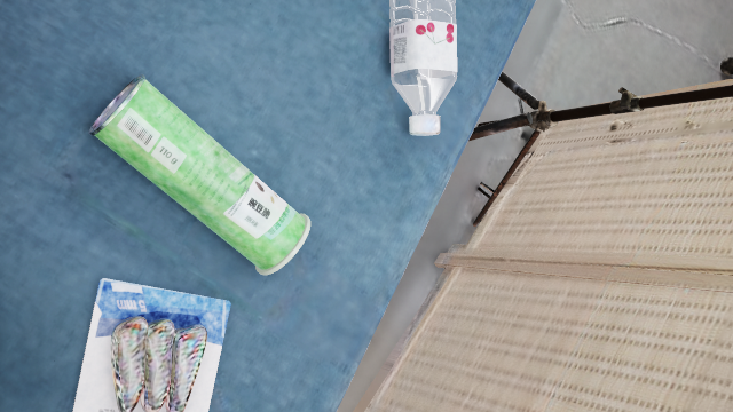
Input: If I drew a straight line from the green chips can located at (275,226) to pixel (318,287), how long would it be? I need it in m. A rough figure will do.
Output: 0.12 metres
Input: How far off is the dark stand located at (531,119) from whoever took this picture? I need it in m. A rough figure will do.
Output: 1.42 metres
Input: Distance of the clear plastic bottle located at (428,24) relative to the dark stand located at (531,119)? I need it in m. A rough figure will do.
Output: 0.67 metres
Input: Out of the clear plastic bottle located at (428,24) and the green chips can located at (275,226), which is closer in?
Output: the green chips can
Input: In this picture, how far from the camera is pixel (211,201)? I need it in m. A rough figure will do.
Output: 0.66 metres
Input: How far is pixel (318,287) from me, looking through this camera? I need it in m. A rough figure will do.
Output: 0.79 metres
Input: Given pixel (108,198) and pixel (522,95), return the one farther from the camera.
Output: pixel (522,95)
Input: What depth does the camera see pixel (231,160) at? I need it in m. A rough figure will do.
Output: 0.67 metres
